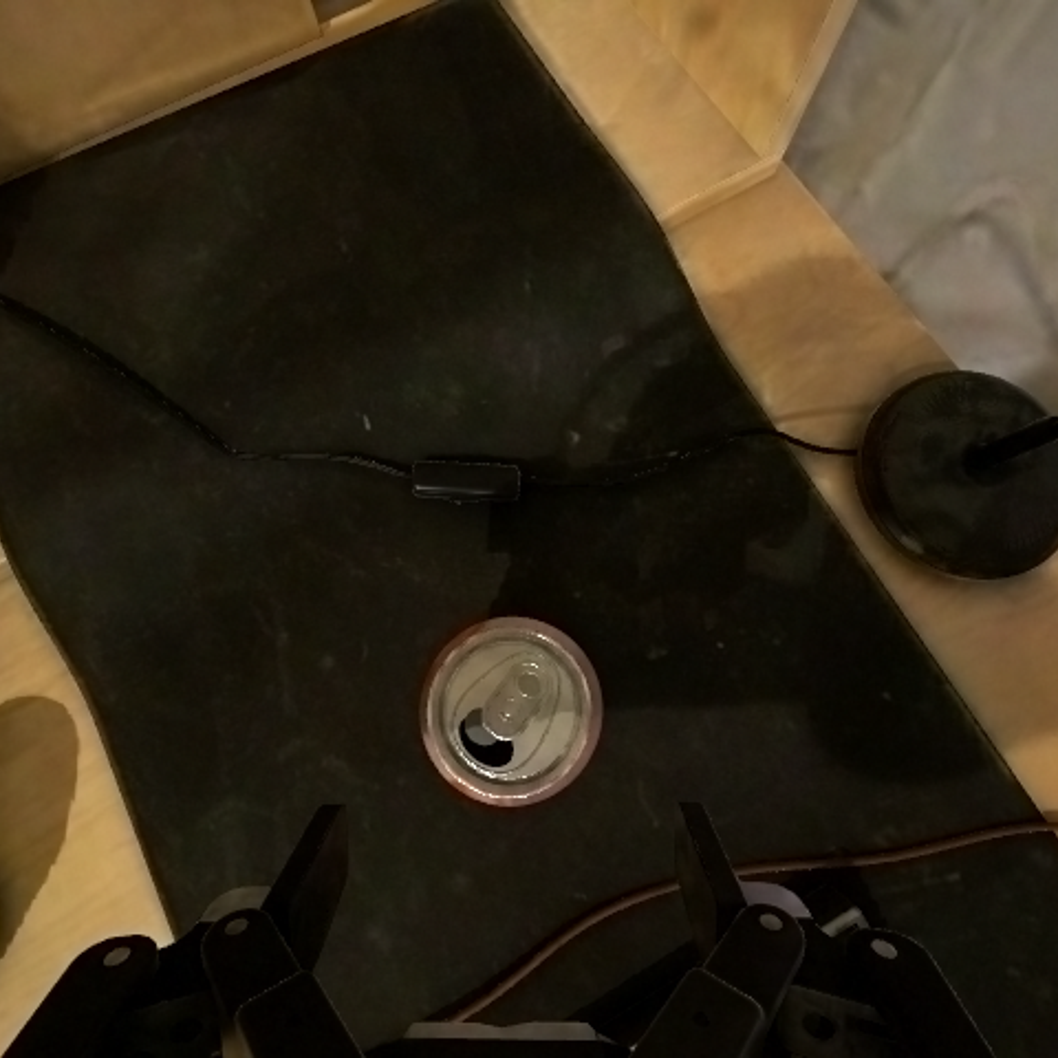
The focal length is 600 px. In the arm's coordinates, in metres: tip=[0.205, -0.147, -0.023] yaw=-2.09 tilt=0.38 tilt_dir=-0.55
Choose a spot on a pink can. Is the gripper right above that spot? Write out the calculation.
Pink can: at (501, 695)
Going straight down, the gripper lands at: (514, 791)
Offset right in the image ≈ -0.004 m
Offset up in the image ≈ 0.030 m
Image right, in the arm's axes = (cos(yaw), sin(yaw)) = (cos(-2.09), sin(-2.09)) = (-0.496, -0.868)
Image up, in the arm's axes = (-sin(yaw), cos(yaw)) = (0.868, -0.496)
Move = offset right * image right + offset up * image up = -0.004 * (-0.496, -0.868) + 0.030 * (0.868, -0.496) = (0.028, -0.011) m
Target = tip + move = (0.205, -0.147) + (0.028, -0.011) = (0.233, -0.158) m
Distance to move = sqrt(0.028^2 + (-0.011)^2) = 0.030 m
Lined up (within 0.02 m)? 0.030 >= 0.02, so no
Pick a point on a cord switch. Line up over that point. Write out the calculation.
Cord switch: at (452, 477)
Going straight down, the gripper lands at: (514, 791)
Offset right in the image ≈ -0.035 m
Offset up in the image ≈ 0.139 m
Image right, in the arm's axes = (cos(yaw), sin(yaw)) = (cos(-2.09), sin(-2.09)) = (-0.496, -0.868)
Image up, in the arm's axes = (-sin(yaw), cos(yaw)) = (0.868, -0.496)
Move = offset right * image right + offset up * image up = -0.035 * (-0.496, -0.868) + 0.139 * (0.868, -0.496) = (0.138, -0.039) m
Target = tip + move = (0.205, -0.147) + (0.138, -0.039) = (0.343, -0.186) m
Distance to move = sqrt(0.138^2 + (-0.039)^2) = 0.143 m
Lined up to begin with (within 0.02 m)? 0.143 >= 0.02, so no
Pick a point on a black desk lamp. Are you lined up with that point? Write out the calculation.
Black desk lamp: at (1015, 494)
Going straight down, the gripper lands at: (514, 791)
Offset right in the image ≈ 0.267 m
Offset up in the image ≈ 0.130 m
Image right, in the arm's axes = (cos(yaw), sin(yaw)) = (cos(-2.09), sin(-2.09)) = (-0.496, -0.868)
Image up, in the arm's axes = (-sin(yaw), cos(yaw)) = (0.868, -0.496)
Move = offset right * image right + offset up * image up = 0.267 * (-0.496, -0.868) + 0.130 * (0.868, -0.496) = (-0.020, -0.296) m
Target = tip + move = (0.205, -0.147) + (-0.020, -0.296) = (0.185, -0.443) m
Distance to move = sqrt((-0.020)^2 + (-0.296)^2) = 0.297 m
Lined up (within 0.02 m)? 0.297 >= 0.02, so no
